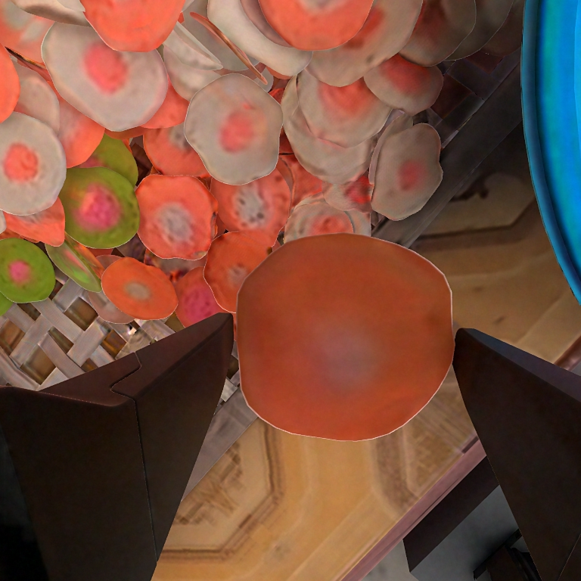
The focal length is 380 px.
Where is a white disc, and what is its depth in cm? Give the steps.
Position in the image: (250, 144)
Opposite edges: (199, 155), (277, 102)
Size in pixels = √((277 − 199)² + (155 − 102)²) = 94 px
Physical size ≈ 6.6 cm
Distance = focal length × physical size / size in pixels = 380 × 6.6 / 94 = 26.7 cm
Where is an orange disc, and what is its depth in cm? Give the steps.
Position in the image: (151, 290)
Opposite edges: (113, 262), (167, 316)
Size in pixels = √((167 − 113)² + (316 − 262)²) = 76 px
Physical size ≈ 6.6 cm
Distance = focal length × physical size / size in pixels = 380 × 6.6 / 76 = 33.0 cm
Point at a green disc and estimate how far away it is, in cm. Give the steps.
Position in the image: (21, 271)
Opposite edges: (27, 240), (27, 302)
Size in pixels = 302 − 240 = 62 px
Physical size ≈ 6.0 cm
Distance = focal length × physical size / size in pixels = 380 × 6.0 / 62 = 36.8 cm
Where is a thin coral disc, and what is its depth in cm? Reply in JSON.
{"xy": [206, 21], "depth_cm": 20.8}
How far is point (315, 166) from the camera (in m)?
0.273
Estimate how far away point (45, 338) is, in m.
0.375
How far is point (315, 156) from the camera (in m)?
0.271
